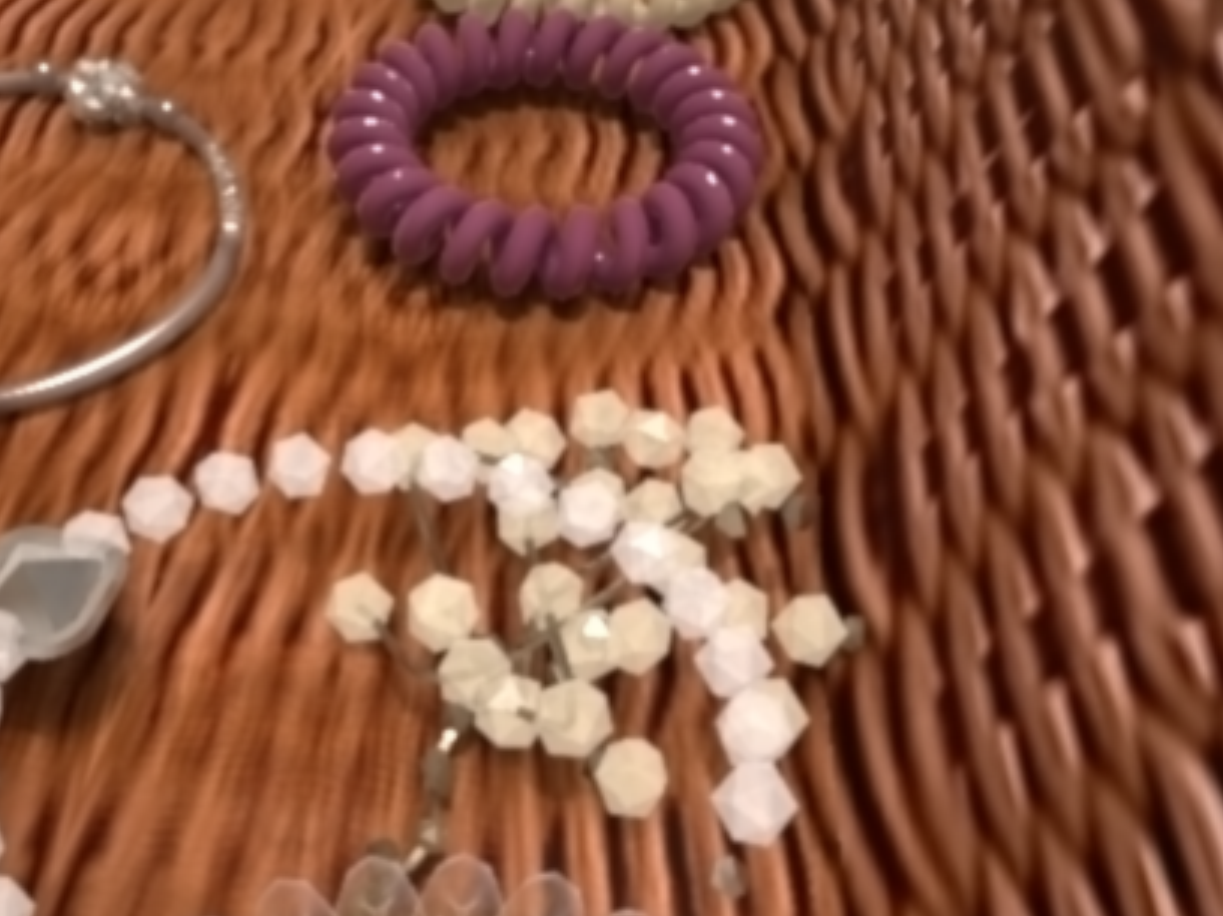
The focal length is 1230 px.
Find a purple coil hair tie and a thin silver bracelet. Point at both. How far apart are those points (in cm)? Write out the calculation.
Purple coil hair tie: pixel (698, 208), depth ≈ 13.9 cm
Thin silver bracelet: pixel (100, 94), depth ≈ 15.5 cm
Gap in the image plane ≈ 7.5 cm
Depth gap = 15.5 - 13.9 = 1.6 cm
Distance = √(gap in the image plane² + depth gap²) = √(7.5² + 1.6²) = 7.7 cm
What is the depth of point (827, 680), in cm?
10.6
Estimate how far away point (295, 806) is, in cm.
10.0
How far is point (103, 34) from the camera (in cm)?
17.5
